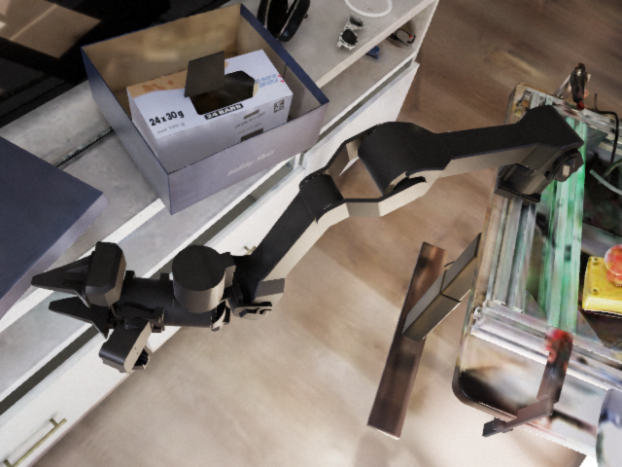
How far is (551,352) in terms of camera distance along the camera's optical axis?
0.60 meters

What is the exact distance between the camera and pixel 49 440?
3.330ft

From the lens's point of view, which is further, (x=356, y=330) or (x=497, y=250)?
(x=356, y=330)

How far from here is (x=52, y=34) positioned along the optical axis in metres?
0.78

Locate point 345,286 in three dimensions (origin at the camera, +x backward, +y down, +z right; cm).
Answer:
(-147.8, 15.8, 10.3)

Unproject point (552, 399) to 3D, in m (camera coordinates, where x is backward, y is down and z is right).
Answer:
(-0.557, 0.186, 0.272)

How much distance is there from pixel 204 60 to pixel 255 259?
0.35 m

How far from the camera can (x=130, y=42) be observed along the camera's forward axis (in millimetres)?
838

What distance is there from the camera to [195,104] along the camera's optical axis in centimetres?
81.1

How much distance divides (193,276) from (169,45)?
549mm

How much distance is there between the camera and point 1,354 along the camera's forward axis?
850mm

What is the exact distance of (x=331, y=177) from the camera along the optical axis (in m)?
0.53

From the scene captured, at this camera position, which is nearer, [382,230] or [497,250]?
[497,250]

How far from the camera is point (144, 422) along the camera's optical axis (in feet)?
3.96

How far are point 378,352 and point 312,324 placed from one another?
20.1 centimetres

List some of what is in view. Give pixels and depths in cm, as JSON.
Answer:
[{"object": "black-spotted white sunglasses", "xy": [345, 39], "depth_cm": 107.3}, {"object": "open box", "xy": [116, 63], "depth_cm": 85.5}]

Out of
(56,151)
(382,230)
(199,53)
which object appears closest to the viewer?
(56,151)

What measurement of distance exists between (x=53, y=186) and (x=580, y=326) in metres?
0.71
